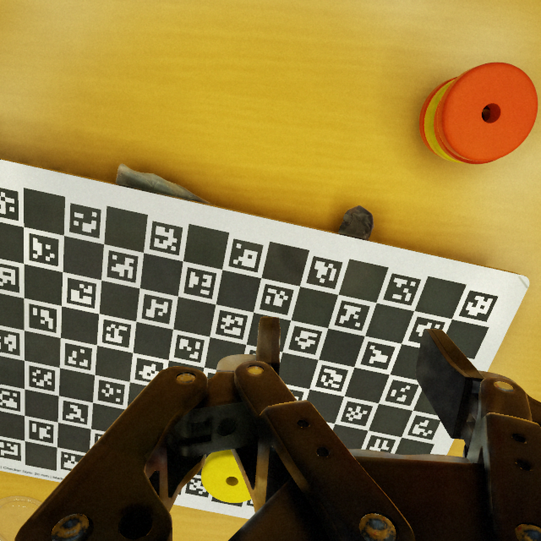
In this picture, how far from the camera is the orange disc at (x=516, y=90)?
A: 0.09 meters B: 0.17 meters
B
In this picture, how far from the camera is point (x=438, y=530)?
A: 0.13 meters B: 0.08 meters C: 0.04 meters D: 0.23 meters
B
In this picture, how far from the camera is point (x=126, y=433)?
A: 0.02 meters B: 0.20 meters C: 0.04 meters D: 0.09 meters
D
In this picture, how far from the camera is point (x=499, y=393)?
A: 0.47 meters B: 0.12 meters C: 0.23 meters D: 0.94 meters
B
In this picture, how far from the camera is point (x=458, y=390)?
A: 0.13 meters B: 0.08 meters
A
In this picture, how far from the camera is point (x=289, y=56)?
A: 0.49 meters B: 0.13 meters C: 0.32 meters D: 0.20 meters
D
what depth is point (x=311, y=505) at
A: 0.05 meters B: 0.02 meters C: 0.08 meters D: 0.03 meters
C
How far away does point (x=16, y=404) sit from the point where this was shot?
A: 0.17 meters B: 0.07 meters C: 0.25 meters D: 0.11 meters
C
